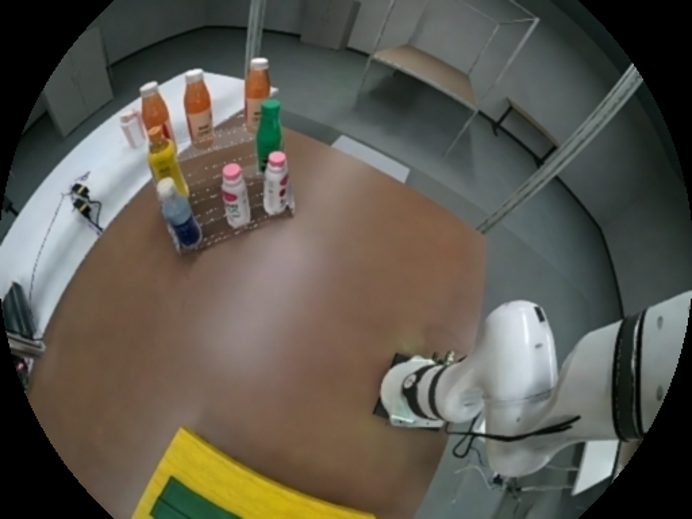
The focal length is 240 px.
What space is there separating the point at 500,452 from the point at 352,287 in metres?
0.500

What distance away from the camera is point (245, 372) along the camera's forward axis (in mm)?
460

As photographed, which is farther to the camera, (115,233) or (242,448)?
(115,233)

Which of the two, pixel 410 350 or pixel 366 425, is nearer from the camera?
pixel 366 425

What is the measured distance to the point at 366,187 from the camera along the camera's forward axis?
0.801 m

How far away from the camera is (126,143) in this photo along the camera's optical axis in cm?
62.8

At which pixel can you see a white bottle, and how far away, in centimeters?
[230,188], 47.1 centimeters

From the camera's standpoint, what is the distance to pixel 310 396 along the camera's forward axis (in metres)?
0.473

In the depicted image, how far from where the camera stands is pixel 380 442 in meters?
0.455

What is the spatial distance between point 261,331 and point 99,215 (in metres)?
0.705

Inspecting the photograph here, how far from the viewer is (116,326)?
394 mm

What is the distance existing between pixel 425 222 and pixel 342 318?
1.491ft

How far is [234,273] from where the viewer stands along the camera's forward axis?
0.552 metres

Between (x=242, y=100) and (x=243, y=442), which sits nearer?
(x=243, y=442)

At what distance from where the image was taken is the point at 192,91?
0.336m

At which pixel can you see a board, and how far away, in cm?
(187, 454), 28.3 cm

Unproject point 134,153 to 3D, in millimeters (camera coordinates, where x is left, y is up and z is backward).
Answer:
(840, 422, -621)

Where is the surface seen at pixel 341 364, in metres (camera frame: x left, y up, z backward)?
(0.011, -0.245, -0.525)

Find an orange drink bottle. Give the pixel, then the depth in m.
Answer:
(203, 118), 0.402 m

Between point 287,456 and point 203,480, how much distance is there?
198 mm
